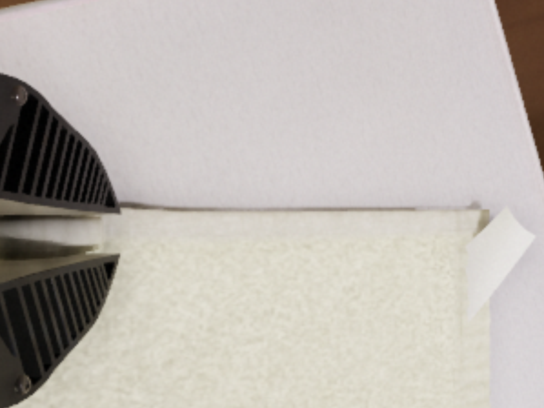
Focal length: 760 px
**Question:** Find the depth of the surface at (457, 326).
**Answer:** Approximately 0.237m

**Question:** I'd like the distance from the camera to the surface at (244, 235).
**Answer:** Approximately 0.214m

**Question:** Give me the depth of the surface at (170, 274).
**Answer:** Approximately 0.205m

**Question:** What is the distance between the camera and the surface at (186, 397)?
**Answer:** Approximately 0.208m

